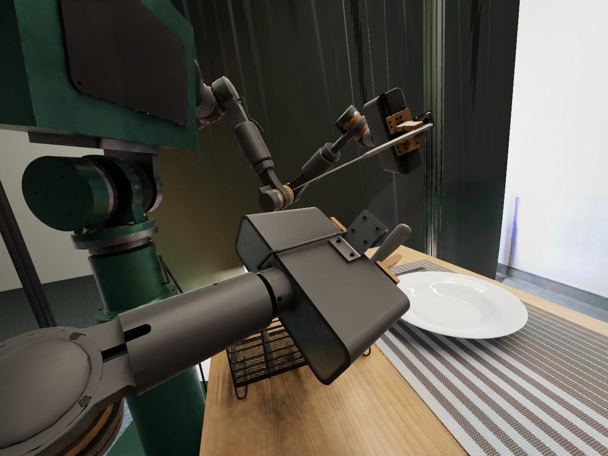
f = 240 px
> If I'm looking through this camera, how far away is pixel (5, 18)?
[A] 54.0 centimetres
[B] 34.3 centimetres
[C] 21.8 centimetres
C
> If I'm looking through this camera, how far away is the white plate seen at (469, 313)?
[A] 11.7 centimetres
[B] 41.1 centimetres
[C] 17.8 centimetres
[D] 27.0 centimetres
B
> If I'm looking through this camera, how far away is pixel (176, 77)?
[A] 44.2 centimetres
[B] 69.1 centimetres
A
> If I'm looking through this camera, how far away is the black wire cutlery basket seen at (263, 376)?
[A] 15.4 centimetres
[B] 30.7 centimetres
B
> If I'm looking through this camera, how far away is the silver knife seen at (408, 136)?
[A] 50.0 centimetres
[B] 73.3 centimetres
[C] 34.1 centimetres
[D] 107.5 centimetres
C
